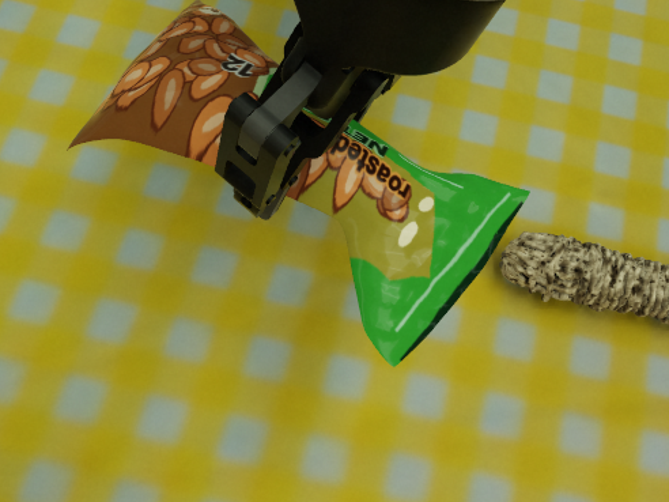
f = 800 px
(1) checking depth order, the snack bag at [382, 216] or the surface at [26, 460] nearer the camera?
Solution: That would be the snack bag at [382, 216].
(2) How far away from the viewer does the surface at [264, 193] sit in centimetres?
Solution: Estimated at 30.9 centimeters.
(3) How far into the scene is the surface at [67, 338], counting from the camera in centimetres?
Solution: 54.0 centimeters, roughly.
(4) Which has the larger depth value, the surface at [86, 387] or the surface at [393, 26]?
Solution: The surface at [86, 387].
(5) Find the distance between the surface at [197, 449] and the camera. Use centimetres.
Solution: I'd estimate 51.6 centimeters.
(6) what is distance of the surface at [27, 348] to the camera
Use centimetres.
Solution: About 53.6 centimeters from the camera.
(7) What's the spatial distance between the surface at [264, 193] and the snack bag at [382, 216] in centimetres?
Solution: About 6.9 centimeters.
